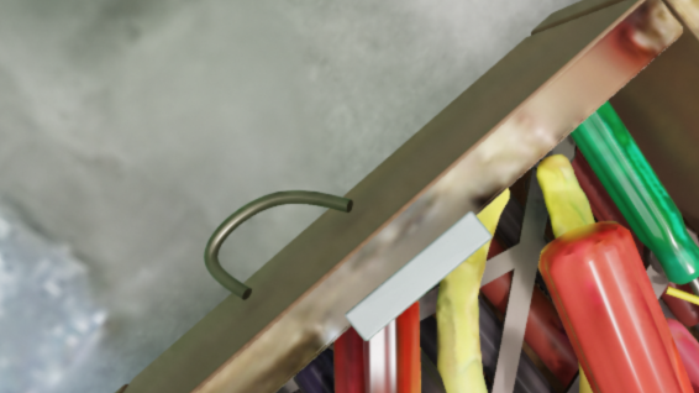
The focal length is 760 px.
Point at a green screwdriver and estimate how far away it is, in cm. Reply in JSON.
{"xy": [644, 200], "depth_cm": 24.9}
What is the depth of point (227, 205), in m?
0.751
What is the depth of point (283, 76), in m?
0.740
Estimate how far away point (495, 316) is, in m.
0.273
